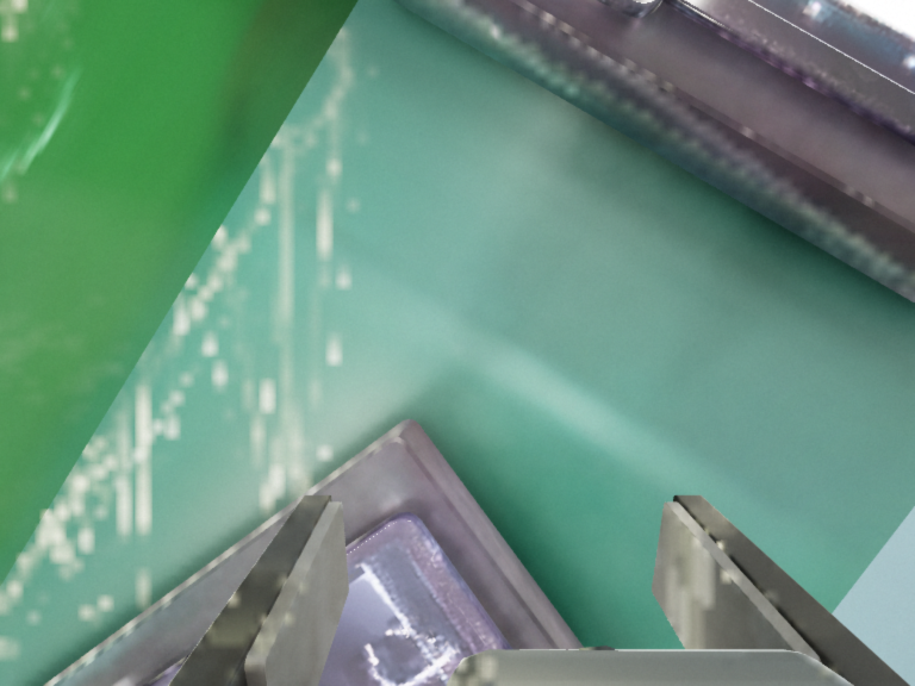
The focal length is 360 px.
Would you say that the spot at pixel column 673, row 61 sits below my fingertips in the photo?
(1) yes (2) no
2

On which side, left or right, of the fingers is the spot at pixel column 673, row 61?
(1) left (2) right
2

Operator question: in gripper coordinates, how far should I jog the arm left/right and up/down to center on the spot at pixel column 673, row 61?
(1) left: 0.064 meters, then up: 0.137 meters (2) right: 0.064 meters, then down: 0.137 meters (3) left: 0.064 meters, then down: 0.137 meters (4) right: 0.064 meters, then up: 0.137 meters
4

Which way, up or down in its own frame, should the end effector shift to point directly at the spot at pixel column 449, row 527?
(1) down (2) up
1

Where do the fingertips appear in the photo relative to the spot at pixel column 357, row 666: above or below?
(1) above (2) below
1

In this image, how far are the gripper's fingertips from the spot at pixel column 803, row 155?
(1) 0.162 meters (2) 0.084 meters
1

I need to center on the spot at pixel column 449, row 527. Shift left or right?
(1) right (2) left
2

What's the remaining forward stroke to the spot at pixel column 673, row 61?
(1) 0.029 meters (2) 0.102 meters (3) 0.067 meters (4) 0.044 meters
3

